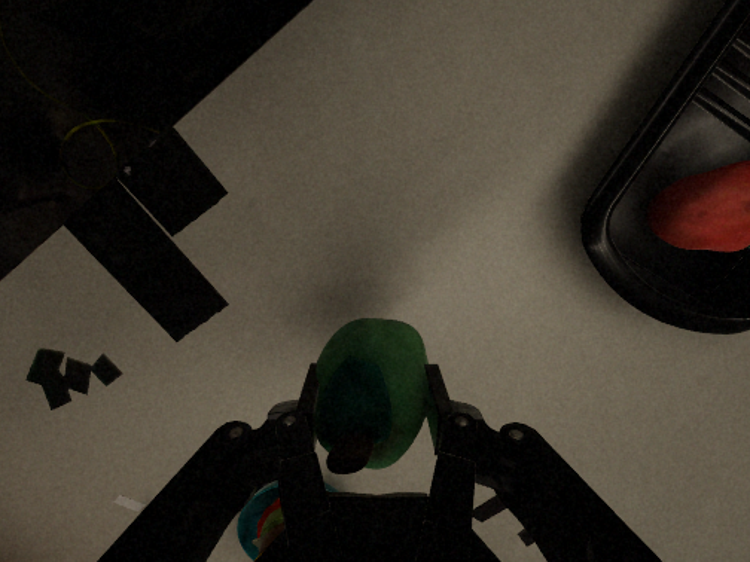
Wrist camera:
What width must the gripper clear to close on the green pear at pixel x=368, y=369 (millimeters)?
49 millimeters

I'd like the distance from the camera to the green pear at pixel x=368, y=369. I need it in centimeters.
14.0 centimeters

